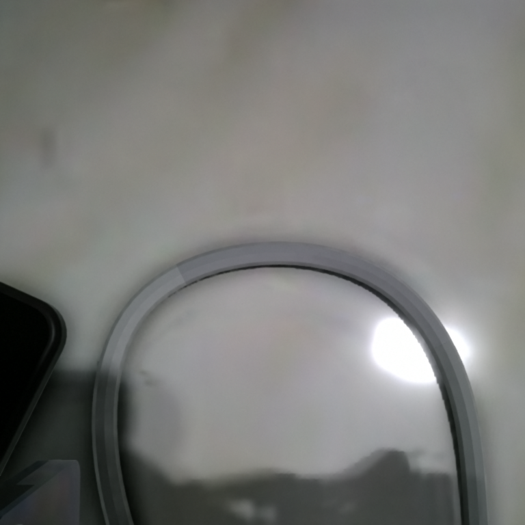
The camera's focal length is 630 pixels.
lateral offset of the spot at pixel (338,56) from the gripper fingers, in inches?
About 0.6 in right, I think.

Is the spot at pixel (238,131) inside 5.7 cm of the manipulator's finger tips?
no

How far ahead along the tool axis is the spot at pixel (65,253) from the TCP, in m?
0.044 m along the approach axis.

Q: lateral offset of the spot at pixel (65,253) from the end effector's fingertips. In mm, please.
Around 65 mm left.

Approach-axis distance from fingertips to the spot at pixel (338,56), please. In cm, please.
Approximately 5.3 cm.

